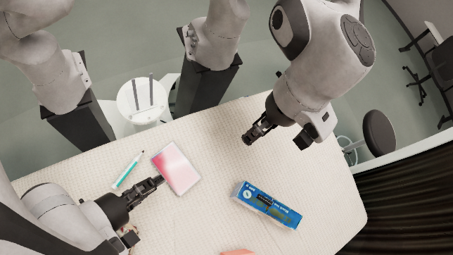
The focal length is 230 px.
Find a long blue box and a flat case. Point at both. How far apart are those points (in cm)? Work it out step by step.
Long blue box: at (242, 193), depth ~ 55.1 cm
Flat case: at (179, 165), depth ~ 57.9 cm
Offset across the image ~ 17.3 cm
Depth offset = 57.9 - 55.1 = 2.8 cm
Straight-line distance = sqrt(offset across the image**2 + depth offset**2) = sqrt(17.3**2 + 2.8**2) = 17.5 cm
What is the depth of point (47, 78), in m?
0.429
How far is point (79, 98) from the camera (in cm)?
58.0
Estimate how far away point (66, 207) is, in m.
0.255
